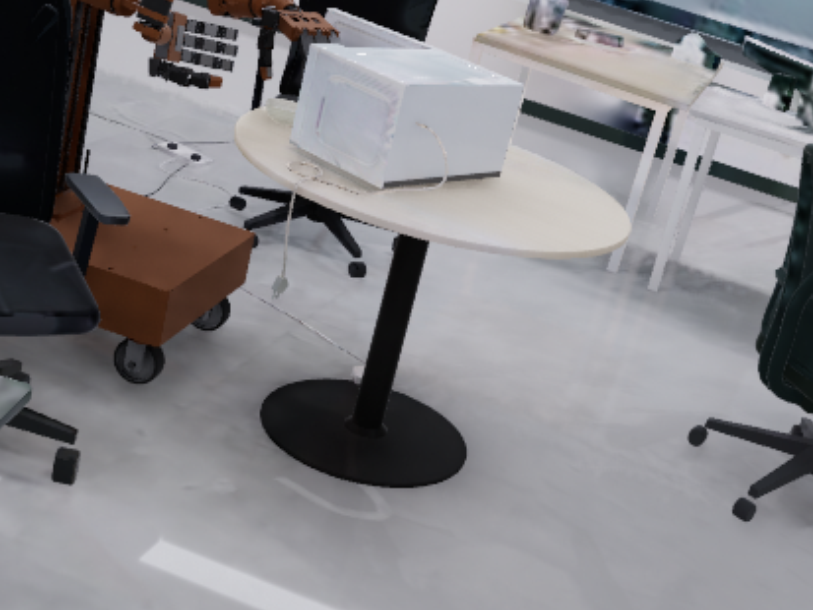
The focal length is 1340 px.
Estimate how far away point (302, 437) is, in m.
3.437
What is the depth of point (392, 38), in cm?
344.7
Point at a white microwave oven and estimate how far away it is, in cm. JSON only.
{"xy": [343, 107], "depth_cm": 304.1}
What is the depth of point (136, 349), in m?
3.405
